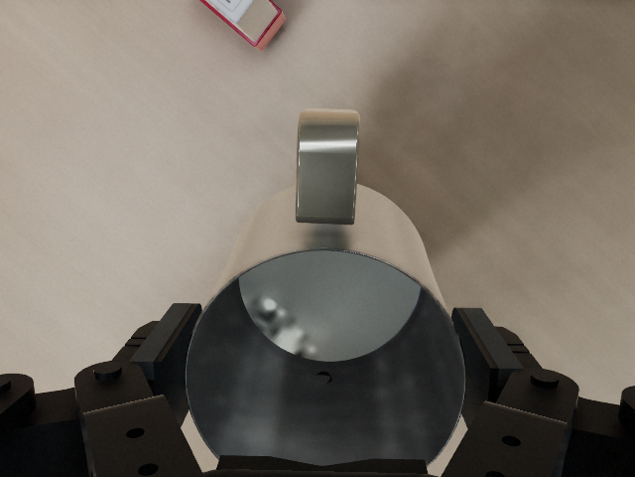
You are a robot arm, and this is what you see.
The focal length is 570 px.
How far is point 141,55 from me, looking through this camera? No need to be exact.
10 in
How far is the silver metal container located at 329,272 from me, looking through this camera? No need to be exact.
8 in
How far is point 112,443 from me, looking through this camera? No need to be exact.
3 in
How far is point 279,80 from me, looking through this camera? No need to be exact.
10 in
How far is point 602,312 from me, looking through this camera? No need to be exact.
11 in
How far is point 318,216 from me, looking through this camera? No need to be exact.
5 in
